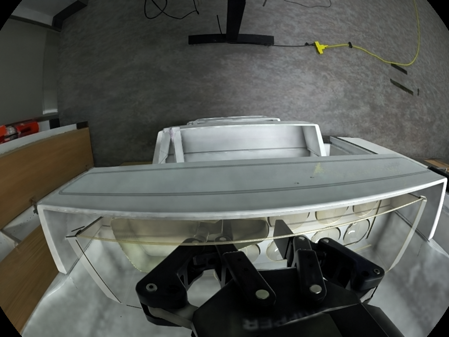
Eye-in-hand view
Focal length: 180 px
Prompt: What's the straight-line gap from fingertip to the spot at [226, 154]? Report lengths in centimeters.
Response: Distance is 35.4 centimeters.

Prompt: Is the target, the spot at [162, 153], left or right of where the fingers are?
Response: Left, as far as I can tell.

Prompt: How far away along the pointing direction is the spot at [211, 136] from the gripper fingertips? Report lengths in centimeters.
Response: 34.4 centimeters from the fingertips.

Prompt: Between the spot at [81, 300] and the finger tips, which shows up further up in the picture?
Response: The finger tips are further up in the picture.

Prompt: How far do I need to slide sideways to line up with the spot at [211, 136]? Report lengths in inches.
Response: Roughly 2.2 inches left.

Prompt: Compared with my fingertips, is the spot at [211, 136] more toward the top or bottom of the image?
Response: The spot at [211, 136] is nearer the top of the image than the fingertips.

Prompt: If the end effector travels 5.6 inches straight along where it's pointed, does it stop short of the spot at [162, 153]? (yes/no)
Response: yes

